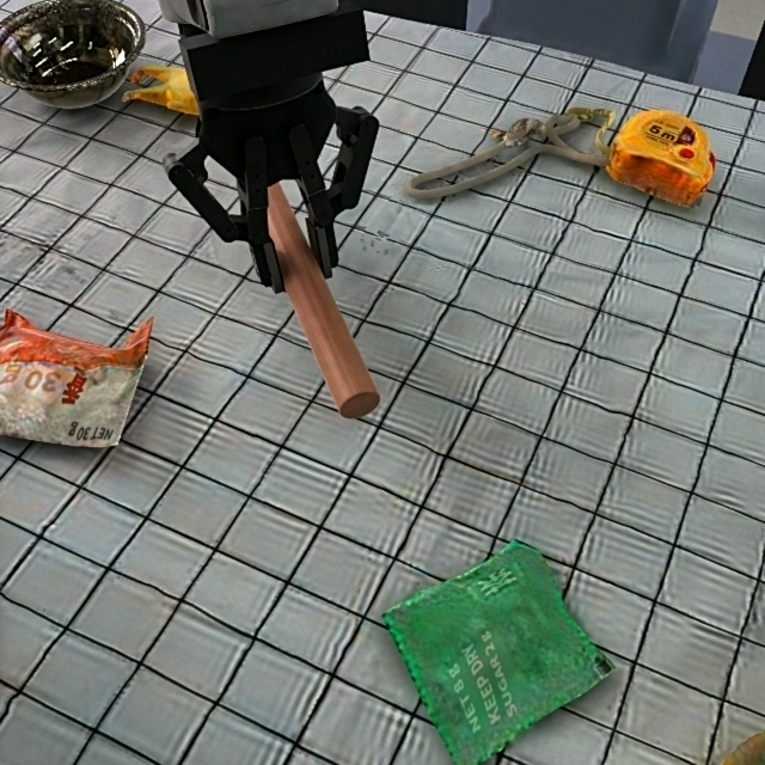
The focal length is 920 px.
1. Quick check: width of the yellow orange tape measure?
A: 1.3 in B: 2.9 in
B
2. Can you see whether the crumpled wrapper or the green packet is farther from the camera?
A: the crumpled wrapper B: the green packet
A
3. What is the distance between the yellow rubber chicken toy at (x=172, y=97) and the green packet at (x=509, y=653), measured point to point?
A: 10.5 in B: 20.4 in C: 39.5 in
B
